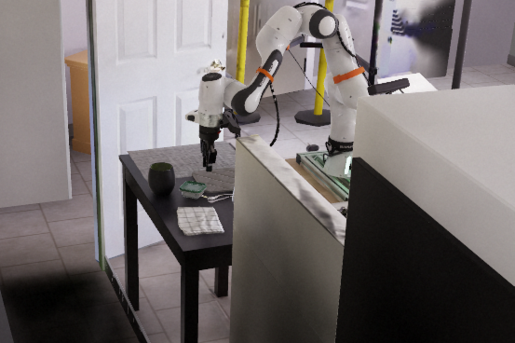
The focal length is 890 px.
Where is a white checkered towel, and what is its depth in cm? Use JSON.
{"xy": [203, 224], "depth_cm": 314.1}
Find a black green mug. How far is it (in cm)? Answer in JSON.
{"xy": [164, 176], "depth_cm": 331.0}
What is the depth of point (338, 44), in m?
3.229
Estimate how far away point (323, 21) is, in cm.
309.7
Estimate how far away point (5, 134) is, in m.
4.792
